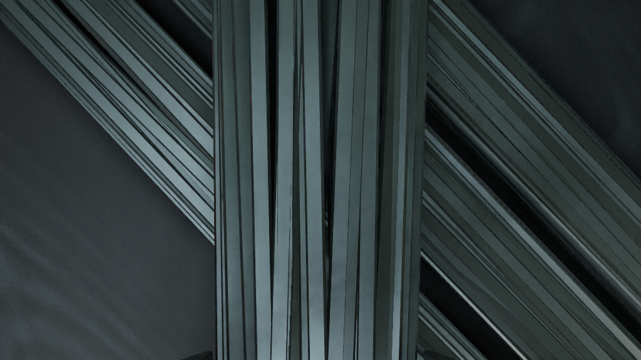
From the lens, the spot at pixel (404, 162) is about 10.6 cm away.
The direct distance between the spot at pixel (260, 254) and the spot at pixel (271, 262) works out to 0.3 cm.
The estimated depth of the spot at pixel (469, 55) from the camera is 15.0 cm.
From where the picture was taken, the spot at pixel (260, 254) is about 10.5 cm away.
Judging by eye, the spot at pixel (587, 295) is 15.2 cm from the camera.
